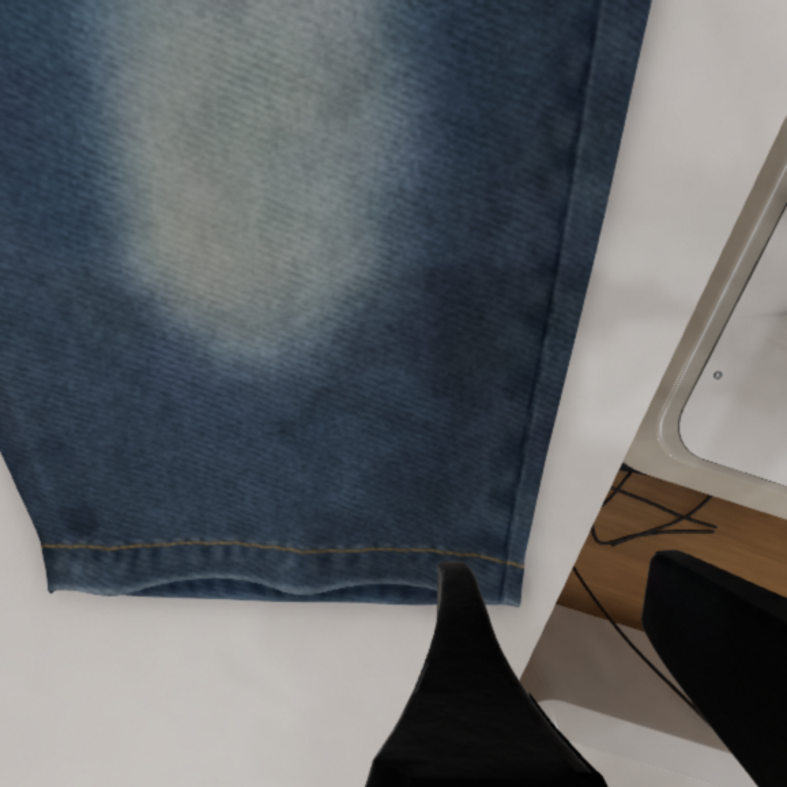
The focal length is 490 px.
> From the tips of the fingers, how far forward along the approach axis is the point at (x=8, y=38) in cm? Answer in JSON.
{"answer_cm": 6.3}
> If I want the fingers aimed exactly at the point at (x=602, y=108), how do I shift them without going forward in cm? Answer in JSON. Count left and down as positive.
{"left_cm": -2.6, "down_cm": -11.8}
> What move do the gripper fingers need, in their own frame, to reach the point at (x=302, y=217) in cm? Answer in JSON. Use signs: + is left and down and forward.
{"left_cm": 6.4, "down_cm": -8.9, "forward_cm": 6.9}
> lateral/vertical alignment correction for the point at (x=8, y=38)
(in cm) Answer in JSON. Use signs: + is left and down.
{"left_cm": 14.4, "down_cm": -13.4}
